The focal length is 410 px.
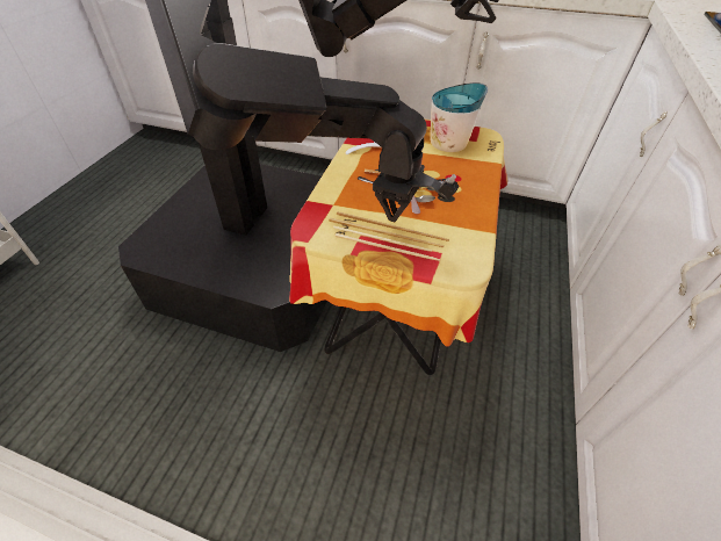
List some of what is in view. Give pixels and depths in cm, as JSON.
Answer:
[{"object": "tablecloth", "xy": [314, 273], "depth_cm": 85.7}, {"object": "white cabinet", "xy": [593, 208], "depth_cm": 128.6}, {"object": "white floral utensil holder", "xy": [456, 124], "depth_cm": 99.8}]

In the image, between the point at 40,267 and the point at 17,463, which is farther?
the point at 40,267

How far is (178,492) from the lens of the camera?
998 millimetres

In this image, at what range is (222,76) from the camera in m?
0.473

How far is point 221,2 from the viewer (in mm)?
881

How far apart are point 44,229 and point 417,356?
5.151 ft

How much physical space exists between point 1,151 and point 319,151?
4.114 feet

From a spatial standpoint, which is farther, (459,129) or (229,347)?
(229,347)

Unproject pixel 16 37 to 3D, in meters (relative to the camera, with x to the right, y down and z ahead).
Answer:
(-1.311, -0.888, 1.484)

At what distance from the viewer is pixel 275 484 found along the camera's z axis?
101.8 cm

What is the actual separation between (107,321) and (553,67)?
5.466 feet

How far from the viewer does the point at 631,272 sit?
93.0 cm

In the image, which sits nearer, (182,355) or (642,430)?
(642,430)

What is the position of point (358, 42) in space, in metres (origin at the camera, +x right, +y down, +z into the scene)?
(-0.011, -0.821, 1.441)

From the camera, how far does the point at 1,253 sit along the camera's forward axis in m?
1.359

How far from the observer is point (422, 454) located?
107.7 cm

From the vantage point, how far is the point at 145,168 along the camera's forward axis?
1921 mm

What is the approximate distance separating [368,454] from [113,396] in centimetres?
73.7
